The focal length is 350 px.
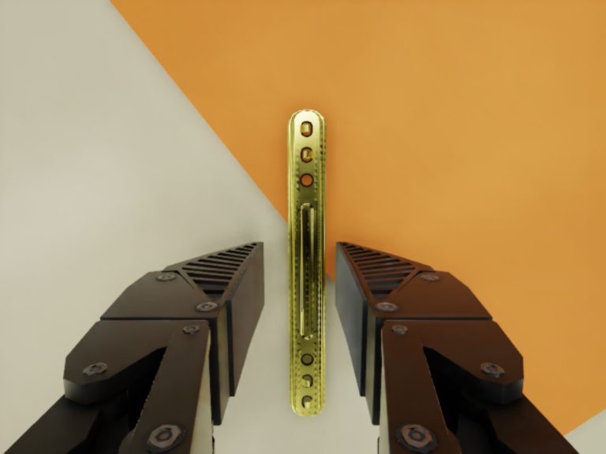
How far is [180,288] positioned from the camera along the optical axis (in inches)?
3.48

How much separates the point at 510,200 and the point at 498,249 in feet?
0.072

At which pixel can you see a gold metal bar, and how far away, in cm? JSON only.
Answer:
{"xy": [304, 332], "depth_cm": 15.7}

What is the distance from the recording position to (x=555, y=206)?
0.494 ft

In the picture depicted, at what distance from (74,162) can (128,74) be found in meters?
0.045

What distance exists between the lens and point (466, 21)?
14.2 cm

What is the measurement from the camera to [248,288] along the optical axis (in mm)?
109

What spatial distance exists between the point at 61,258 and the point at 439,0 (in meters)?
0.196

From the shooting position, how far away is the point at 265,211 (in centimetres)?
15.3

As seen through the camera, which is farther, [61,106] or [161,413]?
[61,106]

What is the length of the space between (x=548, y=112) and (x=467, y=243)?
0.209 ft

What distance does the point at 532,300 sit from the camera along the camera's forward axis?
15.6 cm

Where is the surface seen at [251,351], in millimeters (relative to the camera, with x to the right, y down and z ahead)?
(-24, 58, 161)

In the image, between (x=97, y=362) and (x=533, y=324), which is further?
(x=533, y=324)

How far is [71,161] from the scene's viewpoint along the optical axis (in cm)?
15.1

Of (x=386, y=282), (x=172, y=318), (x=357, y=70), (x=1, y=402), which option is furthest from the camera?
(x=1, y=402)

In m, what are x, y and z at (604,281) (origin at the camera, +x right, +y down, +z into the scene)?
(0.134, 0.024, 0.155)

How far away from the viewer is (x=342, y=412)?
0.540 feet
